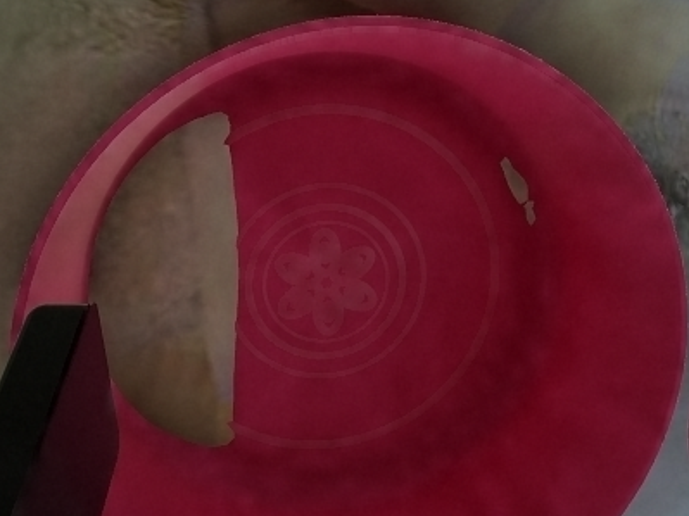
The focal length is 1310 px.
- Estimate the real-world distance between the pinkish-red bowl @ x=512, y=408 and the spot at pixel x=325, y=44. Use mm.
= 92
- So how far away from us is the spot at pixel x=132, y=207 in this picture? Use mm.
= 257
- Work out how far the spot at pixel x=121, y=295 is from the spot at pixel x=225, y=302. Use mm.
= 21
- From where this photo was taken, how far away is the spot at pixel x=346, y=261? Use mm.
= 271
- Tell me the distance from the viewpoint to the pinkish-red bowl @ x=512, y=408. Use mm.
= 280
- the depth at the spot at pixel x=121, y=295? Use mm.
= 261
